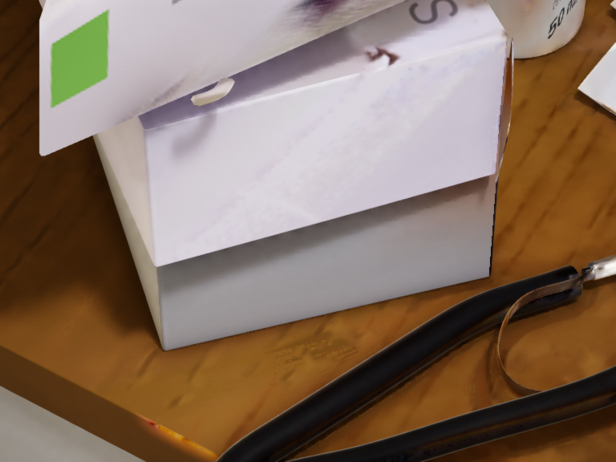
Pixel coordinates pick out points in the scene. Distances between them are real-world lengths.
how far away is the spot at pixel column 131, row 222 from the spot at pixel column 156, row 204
Estimated: 8.4 cm.
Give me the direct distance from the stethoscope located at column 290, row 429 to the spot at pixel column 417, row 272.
I'd say 8.2 cm.
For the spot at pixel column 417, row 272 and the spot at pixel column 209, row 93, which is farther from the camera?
I think the spot at pixel column 417, row 272.
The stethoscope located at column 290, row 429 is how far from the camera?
I'd estimate 74.7 cm.
